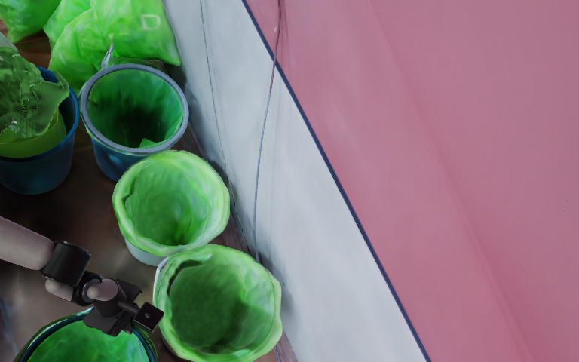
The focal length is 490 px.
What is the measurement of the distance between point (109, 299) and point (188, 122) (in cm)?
71.5

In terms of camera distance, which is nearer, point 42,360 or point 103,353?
point 42,360

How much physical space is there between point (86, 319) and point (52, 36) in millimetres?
960

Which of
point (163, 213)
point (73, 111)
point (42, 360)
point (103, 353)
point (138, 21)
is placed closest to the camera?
point (42, 360)

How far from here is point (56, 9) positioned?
148.3 centimetres

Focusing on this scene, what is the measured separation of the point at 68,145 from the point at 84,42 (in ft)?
0.95

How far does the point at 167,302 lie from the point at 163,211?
1.329 ft

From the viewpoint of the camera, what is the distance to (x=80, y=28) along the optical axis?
1313mm

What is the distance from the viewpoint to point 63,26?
1463 mm

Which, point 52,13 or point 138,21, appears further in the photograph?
point 52,13

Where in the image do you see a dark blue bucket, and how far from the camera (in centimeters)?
[44,176], 125.4 centimeters

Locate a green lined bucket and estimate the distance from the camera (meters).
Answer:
(177, 214), 1.434 meters

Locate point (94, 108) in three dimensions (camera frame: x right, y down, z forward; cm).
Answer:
(-49.5, -18.3, 124.9)

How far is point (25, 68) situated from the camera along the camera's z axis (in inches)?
46.55

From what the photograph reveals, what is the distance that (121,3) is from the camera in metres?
1.31

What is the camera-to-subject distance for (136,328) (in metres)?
1.00

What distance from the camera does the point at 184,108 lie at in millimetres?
1298

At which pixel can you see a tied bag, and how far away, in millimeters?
(132, 20), 1309 millimeters

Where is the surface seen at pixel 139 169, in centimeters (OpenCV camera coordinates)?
(-36.9, -2.9, 120.7)

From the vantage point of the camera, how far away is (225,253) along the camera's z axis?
1170 mm
